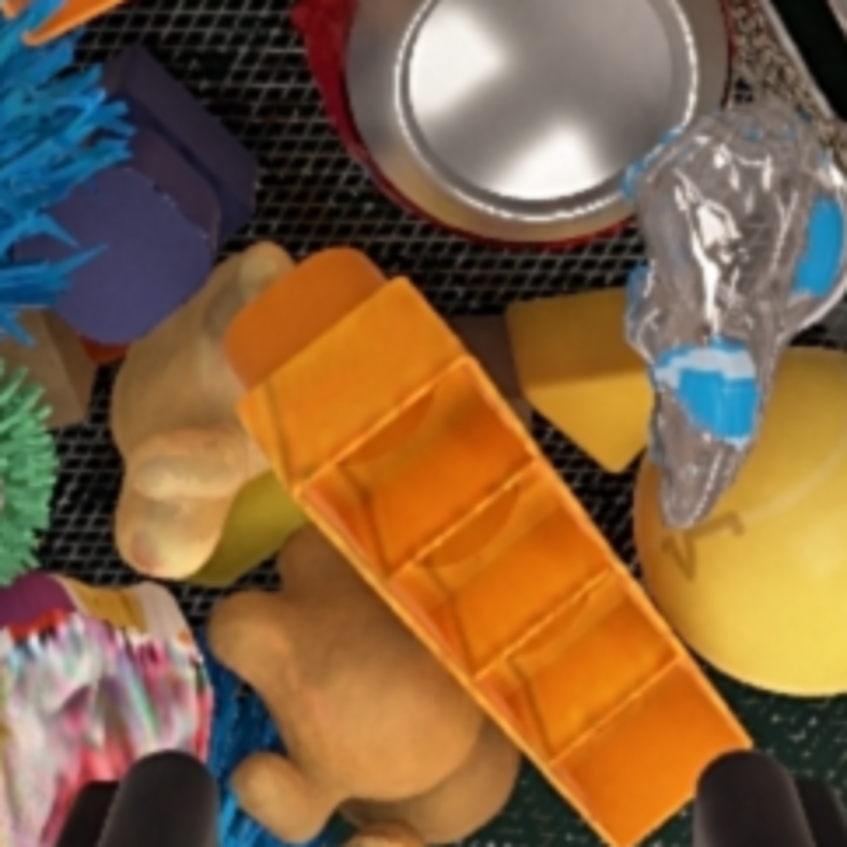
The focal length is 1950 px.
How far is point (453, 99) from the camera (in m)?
0.290
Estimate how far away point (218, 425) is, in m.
0.319
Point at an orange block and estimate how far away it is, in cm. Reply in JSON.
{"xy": [572, 624], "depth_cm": 33.6}
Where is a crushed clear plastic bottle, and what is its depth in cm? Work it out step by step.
Pixel: (712, 211)
Opposite edges: (741, 105), (749, 451)
Apparent size = sqrt((749 - 741)^2 + (451 - 105)^2) = 346 px
Actual size: about 4.9 cm
Distance = focal length * actual size / apparent size = 1950 * 4.9 / 346 = 27.6 cm
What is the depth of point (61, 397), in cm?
32.6
